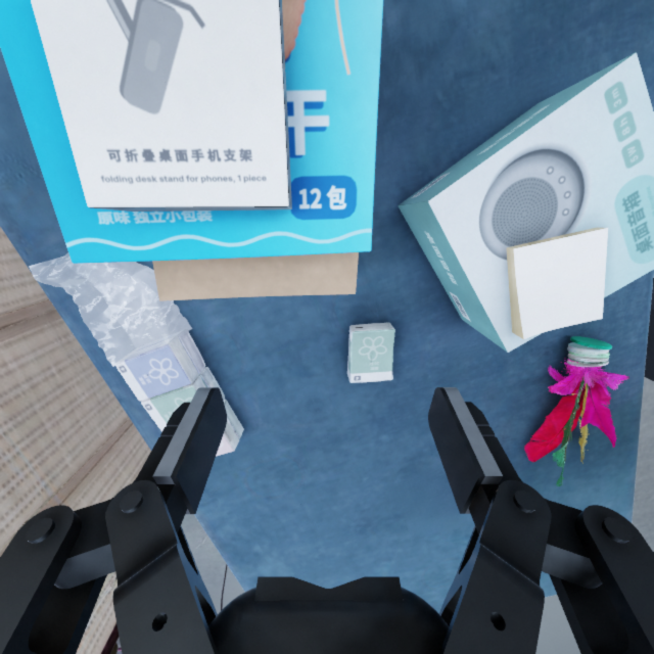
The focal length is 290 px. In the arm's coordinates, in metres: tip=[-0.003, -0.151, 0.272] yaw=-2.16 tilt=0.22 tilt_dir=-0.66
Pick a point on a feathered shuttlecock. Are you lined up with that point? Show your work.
Feathered shuttlecock: pixel (578, 357)
Spot straight below the gripper: (323, 280)
Gap right in the image ≈ 0.314 m
Gap up in the image ≈ -0.091 m
Image right, in the arm's axes = (cos(yaw), sin(yaw)) = (cos(-2.16), sin(-2.16)) = (-0.556, -0.831)
Image up, in the arm's axes = (-sin(yaw), cos(yaw)) = (0.831, -0.556)
Move = gap right × image right + gap up × image up = 0.314 × (-0.556, -0.831) + (-0.091) × (0.831, -0.556) = (-0.250, -0.210) m
Goal = tip + move = (-0.003, -0.151) + (-0.250, -0.210) = (-0.253, -0.361) m
Distance to move = √((-0.250)² + (-0.210)²) = 0.326 m
Lined up (within 0.02 m)? 0.326 ≥ 0.02, so no
